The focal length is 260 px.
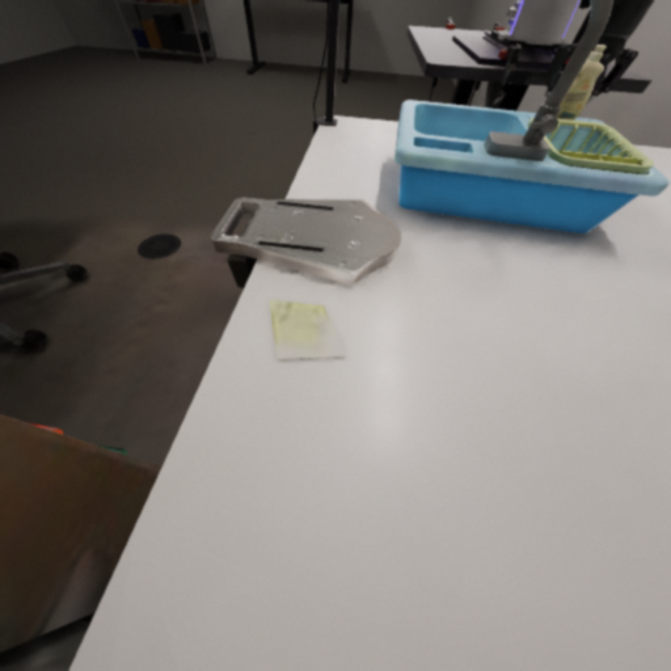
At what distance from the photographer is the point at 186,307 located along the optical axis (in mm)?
1161

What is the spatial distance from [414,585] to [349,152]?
0.749 m

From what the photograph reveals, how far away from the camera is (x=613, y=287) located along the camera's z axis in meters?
0.380

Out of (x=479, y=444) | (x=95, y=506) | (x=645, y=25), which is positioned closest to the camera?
(x=479, y=444)

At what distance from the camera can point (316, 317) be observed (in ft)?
1.050

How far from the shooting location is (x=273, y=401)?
0.260 metres

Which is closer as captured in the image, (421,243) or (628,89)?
(421,243)

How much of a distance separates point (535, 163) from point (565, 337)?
262 millimetres

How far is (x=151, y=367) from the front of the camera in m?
0.985

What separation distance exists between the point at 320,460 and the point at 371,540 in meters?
0.070

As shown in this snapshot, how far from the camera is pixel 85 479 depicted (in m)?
0.516

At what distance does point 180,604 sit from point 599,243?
709mm

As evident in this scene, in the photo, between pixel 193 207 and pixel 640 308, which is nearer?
pixel 640 308

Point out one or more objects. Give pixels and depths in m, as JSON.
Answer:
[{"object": "thin rectangular sheet", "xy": [308, 326], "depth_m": 0.311}, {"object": "yellow green drainer basket", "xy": [636, 156], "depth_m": 0.393}, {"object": "grey mounting plate", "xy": [366, 233], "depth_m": 0.394}, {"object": "grey toy faucet", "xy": [603, 8], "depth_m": 0.279}, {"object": "chair", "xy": [71, 270], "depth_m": 1.172}, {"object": "blue toy sink", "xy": [427, 143], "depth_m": 0.423}]

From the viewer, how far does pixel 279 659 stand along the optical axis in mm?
164

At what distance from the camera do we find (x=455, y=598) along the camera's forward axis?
184mm

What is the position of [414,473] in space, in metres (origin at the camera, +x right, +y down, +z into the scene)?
(0.070, 0.122, 0.228)

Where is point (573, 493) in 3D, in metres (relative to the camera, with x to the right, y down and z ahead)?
(0.207, 0.137, 0.225)
